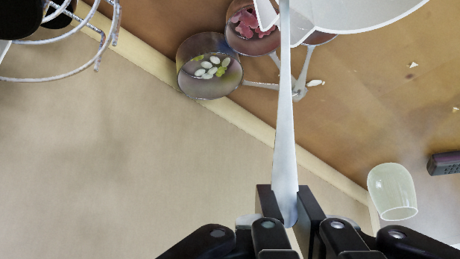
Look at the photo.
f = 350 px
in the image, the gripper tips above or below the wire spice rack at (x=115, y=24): below
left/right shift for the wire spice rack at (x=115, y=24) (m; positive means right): -0.096
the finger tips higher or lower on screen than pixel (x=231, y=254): higher
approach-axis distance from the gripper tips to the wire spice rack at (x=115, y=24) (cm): 7.9
